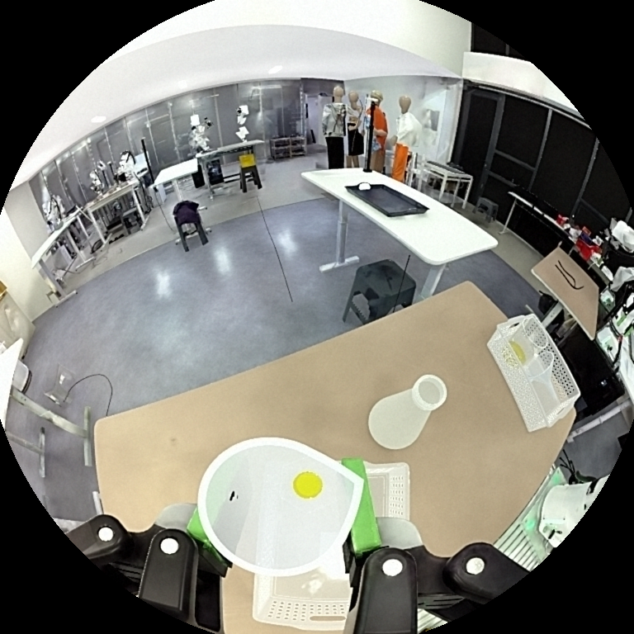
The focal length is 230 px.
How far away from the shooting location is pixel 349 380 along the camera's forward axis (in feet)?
1.470

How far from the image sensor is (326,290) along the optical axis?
1.892 m

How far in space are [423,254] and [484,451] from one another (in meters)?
0.659

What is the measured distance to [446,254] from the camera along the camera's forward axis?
759 mm

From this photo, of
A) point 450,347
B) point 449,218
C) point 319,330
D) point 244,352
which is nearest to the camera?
point 450,347

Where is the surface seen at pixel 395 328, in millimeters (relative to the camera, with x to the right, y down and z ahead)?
(188, 27, 532)

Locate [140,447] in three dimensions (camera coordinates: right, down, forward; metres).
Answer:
(-0.371, 0.275, 0.325)

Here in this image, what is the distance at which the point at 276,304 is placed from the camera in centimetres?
180.1

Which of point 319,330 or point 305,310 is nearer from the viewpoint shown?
point 319,330

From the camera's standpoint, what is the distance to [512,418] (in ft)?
1.169

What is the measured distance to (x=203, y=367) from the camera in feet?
4.690

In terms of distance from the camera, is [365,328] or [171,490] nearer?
[171,490]

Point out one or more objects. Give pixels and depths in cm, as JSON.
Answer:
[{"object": "translucent white conical flask", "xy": [388, 427], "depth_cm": 31.9}, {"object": "black tray", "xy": [381, 201], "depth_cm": 107.0}, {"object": "white plastic basket", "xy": [544, 407], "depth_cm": 35.2}]

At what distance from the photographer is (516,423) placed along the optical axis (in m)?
0.348

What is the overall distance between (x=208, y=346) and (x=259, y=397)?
131.3 cm

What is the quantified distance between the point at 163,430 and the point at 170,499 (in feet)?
0.477

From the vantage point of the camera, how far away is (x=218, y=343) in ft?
5.113

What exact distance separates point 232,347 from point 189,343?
0.371 m
